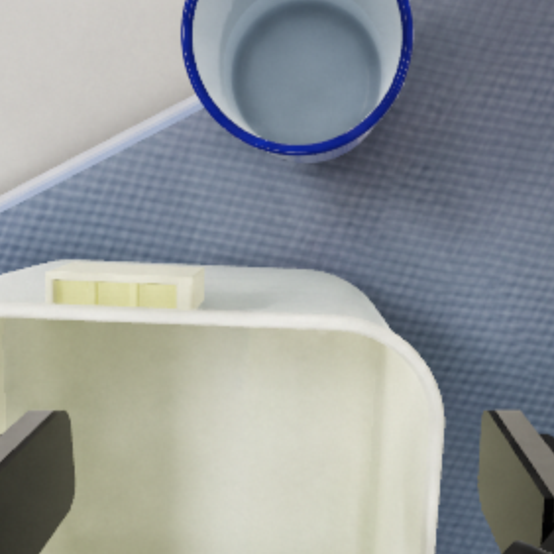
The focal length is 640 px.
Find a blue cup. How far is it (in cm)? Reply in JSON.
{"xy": [276, 52], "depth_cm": 28.3}
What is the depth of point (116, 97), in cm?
30.9
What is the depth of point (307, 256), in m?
0.30
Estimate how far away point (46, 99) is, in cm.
31.0
